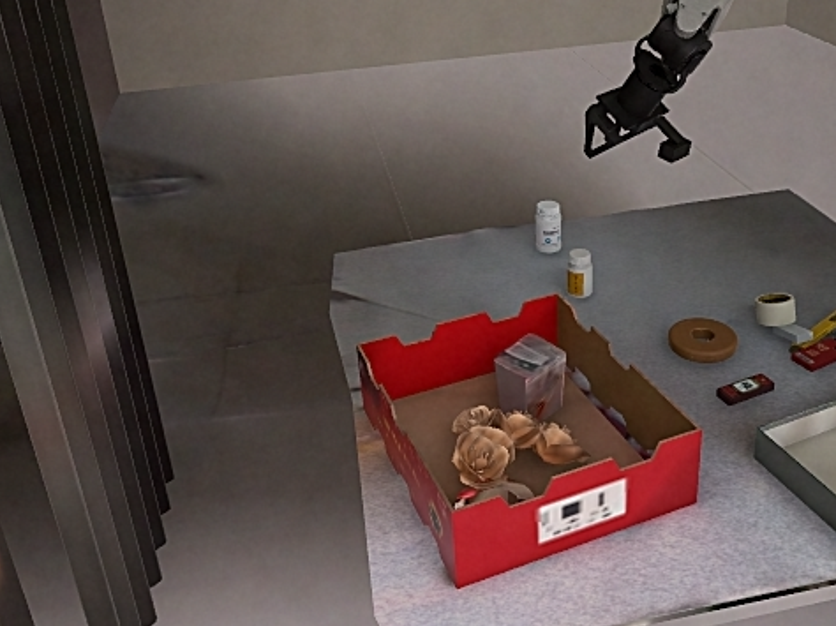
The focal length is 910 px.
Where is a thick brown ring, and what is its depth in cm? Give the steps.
Pixel: (681, 335)
Endpoints: (668, 340), (738, 340)
Apparent size = 738 − 668 = 70 px
Physical size ≈ 8.6 cm
Depth = focal length × physical size ÷ apparent size = 910 × 8.6 ÷ 70 = 111.8 cm
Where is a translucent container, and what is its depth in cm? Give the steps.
Pixel: (528, 383)
Endpoints: (495, 375), (564, 380)
Apparent size = √((564 − 495)² + (380 − 375)²) = 69 px
Physical size ≈ 7.9 cm
Depth = focal length × physical size ÷ apparent size = 910 × 7.9 ÷ 69 = 104.2 cm
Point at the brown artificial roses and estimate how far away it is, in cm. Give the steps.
Pixel: (477, 457)
Endpoints: (453, 455), (560, 425)
Apparent size = √((560 − 453)² + (455 − 425)²) = 111 px
Physical size ≈ 11.7 cm
Depth = focal length × physical size ÷ apparent size = 910 × 11.7 ÷ 111 = 95.9 cm
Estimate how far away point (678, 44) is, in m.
1.19
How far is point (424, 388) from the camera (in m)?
1.10
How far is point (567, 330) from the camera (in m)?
1.11
